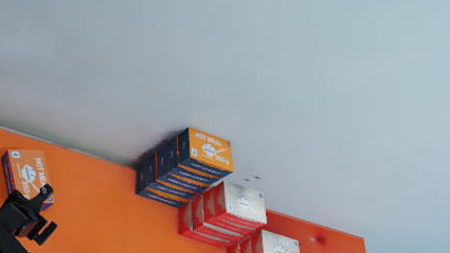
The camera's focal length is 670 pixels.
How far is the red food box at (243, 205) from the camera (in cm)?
225.4
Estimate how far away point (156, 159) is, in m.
2.204
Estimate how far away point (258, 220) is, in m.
2.195
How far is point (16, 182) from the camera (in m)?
1.910
